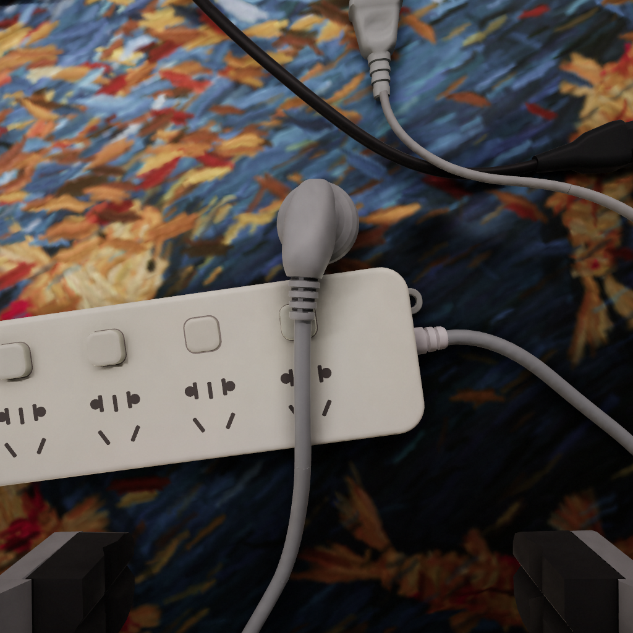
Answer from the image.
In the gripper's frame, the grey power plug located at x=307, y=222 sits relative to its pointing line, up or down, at 9 centimeters up.
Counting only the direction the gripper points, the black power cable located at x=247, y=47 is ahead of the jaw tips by 10 centimeters.
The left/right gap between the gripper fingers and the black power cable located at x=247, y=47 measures 3 centimeters to the left.
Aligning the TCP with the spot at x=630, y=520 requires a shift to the right.
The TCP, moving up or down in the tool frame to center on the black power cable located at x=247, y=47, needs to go 17 centimeters up.
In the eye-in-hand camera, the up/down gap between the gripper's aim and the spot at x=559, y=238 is 9 centimeters up.
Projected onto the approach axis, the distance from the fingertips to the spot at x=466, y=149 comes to 12 centimeters.
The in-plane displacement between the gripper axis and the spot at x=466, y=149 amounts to 7 centimeters to the right and 13 centimeters up.
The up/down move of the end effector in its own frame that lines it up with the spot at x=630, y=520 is 5 centimeters down.
